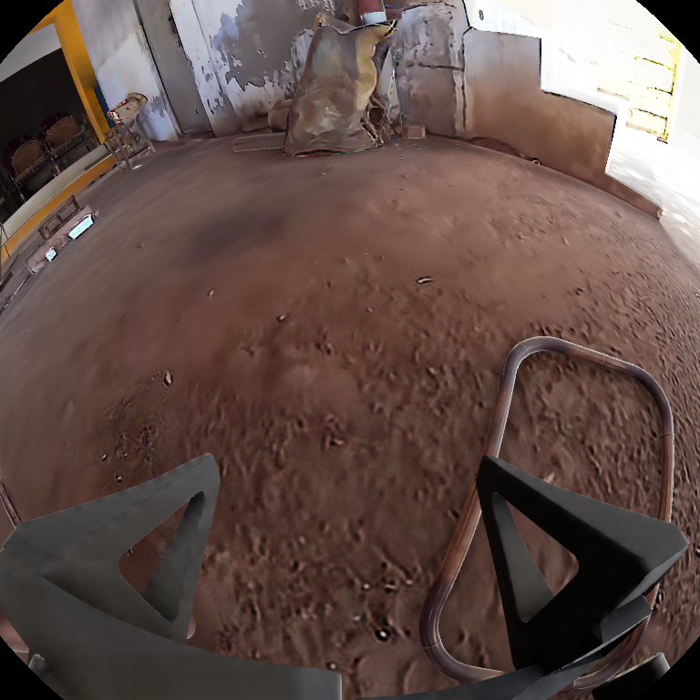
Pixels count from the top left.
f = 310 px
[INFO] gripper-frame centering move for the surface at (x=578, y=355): 34.9 centimeters to the right and 6.7 centimeters down
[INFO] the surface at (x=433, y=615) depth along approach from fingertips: 3.4 centimeters
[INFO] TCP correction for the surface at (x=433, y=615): 8.7 centimeters to the right and 25.8 centimeters down
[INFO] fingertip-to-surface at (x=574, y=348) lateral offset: 34.2 centimeters to the right
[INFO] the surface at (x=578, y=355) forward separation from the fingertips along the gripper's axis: 27.2 centimeters
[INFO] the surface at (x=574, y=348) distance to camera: 38.7 centimeters
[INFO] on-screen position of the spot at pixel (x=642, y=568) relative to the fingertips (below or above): below
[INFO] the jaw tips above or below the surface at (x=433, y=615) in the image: above
